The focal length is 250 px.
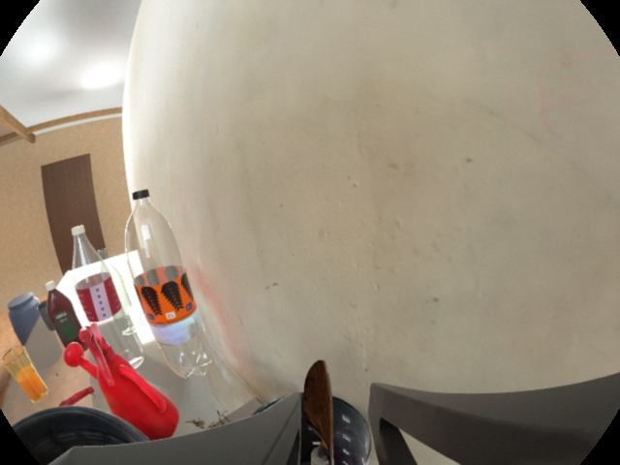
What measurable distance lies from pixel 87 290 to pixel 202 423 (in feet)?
1.061

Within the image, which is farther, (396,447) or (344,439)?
(344,439)

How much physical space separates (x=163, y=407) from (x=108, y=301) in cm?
24.8

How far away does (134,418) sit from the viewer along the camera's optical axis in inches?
8.57

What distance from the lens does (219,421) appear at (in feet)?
0.958

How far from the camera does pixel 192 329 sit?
1.230ft

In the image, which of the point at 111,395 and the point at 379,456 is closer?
the point at 379,456

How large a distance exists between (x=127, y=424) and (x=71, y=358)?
206 mm

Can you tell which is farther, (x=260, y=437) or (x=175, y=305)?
(x=175, y=305)

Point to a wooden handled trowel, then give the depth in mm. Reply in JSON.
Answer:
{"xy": [322, 393], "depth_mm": 128}

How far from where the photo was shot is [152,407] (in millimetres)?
245

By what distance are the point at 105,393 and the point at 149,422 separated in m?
0.078

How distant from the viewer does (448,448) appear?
2.5 cm

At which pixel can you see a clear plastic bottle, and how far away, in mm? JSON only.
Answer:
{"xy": [153, 255], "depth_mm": 321}

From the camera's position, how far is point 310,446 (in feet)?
0.709

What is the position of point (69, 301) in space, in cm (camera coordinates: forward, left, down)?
(40.1, 62.8, 18.1)

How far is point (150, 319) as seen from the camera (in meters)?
0.336

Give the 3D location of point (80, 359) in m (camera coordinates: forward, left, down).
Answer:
(0.233, 0.370, 0.205)

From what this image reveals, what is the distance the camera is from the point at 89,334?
0.588 ft
